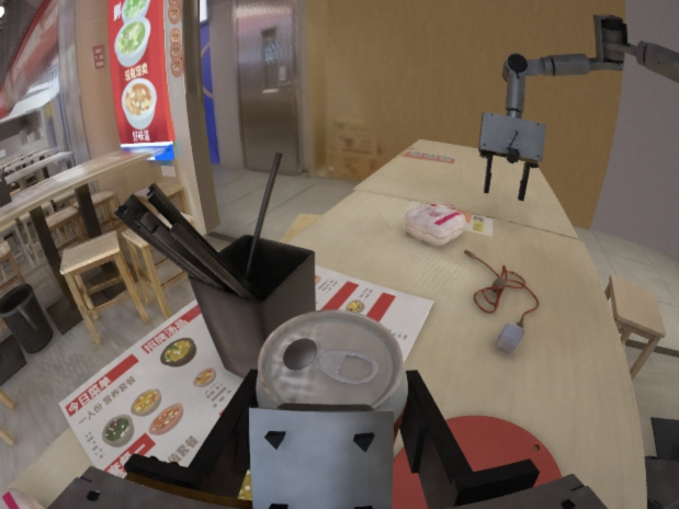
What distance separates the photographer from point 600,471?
0.18 metres

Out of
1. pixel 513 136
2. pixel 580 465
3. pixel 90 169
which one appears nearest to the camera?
pixel 580 465

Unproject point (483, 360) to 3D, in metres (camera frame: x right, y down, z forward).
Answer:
(0.171, 0.127, 0.334)

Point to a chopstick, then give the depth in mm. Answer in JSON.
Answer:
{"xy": [208, 258], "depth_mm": 191}

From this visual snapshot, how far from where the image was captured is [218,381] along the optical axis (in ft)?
1.01

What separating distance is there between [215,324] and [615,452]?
0.44m

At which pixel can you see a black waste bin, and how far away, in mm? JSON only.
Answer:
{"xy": [18, 314], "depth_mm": 961}

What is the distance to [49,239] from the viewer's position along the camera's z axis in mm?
1202

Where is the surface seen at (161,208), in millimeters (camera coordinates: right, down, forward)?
(-136, -35, 213)

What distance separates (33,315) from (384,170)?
6.030 feet

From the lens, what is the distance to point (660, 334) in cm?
66.6

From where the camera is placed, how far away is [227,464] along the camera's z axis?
88mm

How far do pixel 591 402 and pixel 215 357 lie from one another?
453 millimetres

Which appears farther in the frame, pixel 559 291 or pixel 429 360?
pixel 559 291

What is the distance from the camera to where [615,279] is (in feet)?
3.12

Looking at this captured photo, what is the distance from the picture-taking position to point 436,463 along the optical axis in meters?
0.09

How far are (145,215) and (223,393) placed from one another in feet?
0.68

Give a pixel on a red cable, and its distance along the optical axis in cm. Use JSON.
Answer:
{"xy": [517, 332], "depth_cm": 33.4}

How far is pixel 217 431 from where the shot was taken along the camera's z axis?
96 millimetres

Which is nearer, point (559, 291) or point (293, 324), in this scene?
point (293, 324)
